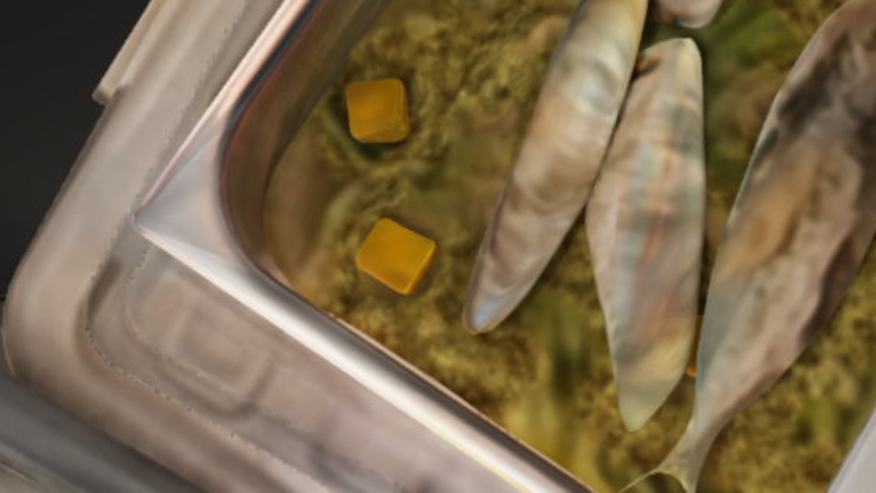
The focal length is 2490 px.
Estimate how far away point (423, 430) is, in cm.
90.1
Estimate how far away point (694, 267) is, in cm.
79.9
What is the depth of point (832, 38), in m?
0.794
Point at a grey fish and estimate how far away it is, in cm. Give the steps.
Location: (819, 205)
Edge pixels: (724, 230), (851, 281)
Span in pixels = √((851 − 724)² + (281 − 230)²) = 137 px
Actual span ≈ 4.4 cm
Depth = focal length × actual span ÷ span in pixels = 2490 × 4.4 ÷ 137 = 80.0 cm
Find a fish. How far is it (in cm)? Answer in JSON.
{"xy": [548, 191], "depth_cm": 80.5}
